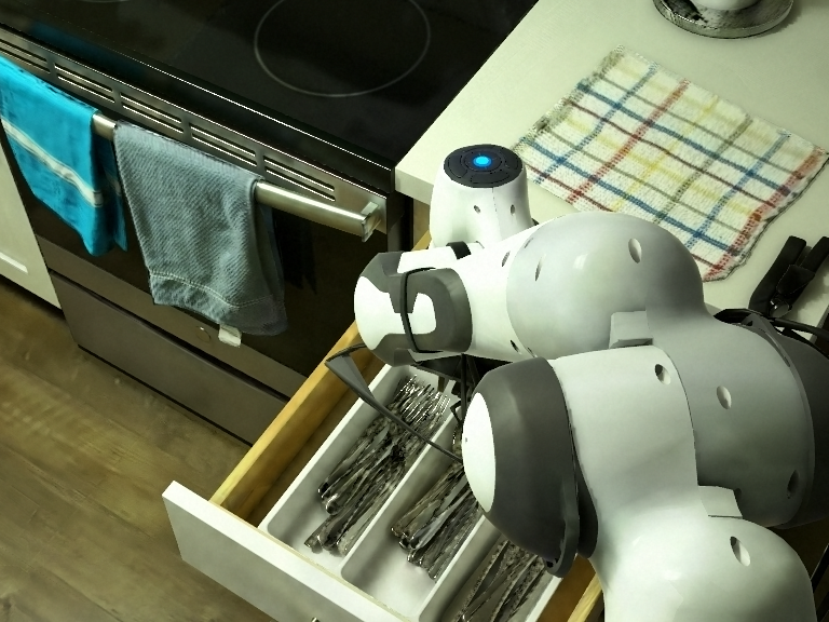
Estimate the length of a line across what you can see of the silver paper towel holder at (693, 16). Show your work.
Physical span ≈ 13.7 cm
Edge pixels: (668, 19), (783, 19)
Apparent span = 783 - 668 = 115 px
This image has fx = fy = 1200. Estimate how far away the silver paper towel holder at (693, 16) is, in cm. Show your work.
Distance = focal length × physical span / apparent span = 1200 × 13.7 / 115 = 143.0 cm
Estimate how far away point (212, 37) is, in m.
1.582
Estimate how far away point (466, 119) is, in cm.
144.0
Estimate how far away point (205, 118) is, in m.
1.560
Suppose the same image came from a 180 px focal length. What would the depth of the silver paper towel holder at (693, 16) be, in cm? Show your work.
Distance = focal length × physical span / apparent span = 180 × 13.7 / 115 = 21.4 cm
